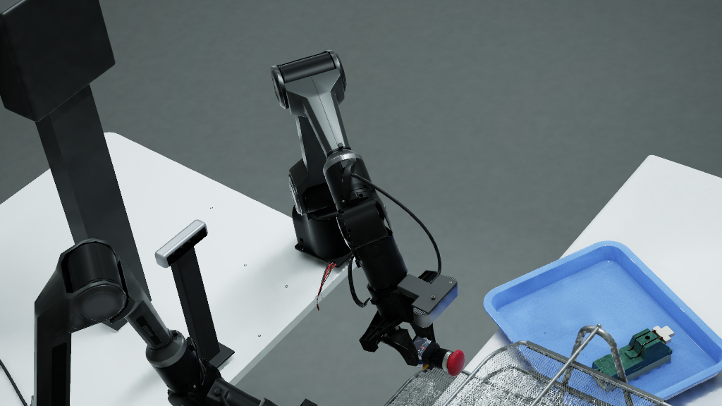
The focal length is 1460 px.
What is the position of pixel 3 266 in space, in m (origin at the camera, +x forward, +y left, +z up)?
(2.470, 0.603, -0.108)

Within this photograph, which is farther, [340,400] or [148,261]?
[340,400]

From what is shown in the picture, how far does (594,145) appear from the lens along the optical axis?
376.6 cm

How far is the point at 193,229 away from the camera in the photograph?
2.08m

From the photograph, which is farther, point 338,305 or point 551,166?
point 551,166

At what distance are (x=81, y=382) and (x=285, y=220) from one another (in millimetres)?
454

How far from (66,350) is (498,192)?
1.95m

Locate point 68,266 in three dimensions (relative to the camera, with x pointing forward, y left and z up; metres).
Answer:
(1.847, 0.369, -0.081)

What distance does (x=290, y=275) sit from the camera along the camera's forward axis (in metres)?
2.38

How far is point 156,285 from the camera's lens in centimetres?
239.2

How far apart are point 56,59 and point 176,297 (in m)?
0.52

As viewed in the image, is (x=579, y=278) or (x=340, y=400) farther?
(x=340, y=400)

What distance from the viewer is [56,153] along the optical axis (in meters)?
2.09

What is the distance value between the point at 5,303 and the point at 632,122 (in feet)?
6.42

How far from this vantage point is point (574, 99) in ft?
12.86

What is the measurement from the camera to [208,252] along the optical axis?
2.44 m

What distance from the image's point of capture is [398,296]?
1.96 m
